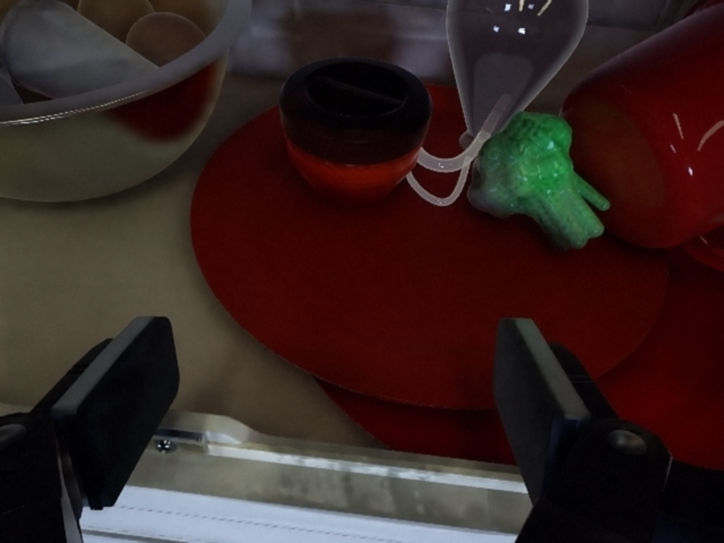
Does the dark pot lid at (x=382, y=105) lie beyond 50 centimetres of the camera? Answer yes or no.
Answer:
No.
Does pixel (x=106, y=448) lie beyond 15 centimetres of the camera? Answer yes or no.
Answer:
No.
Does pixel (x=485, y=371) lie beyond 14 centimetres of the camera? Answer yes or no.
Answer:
Yes.
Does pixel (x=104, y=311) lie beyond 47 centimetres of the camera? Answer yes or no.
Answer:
No.
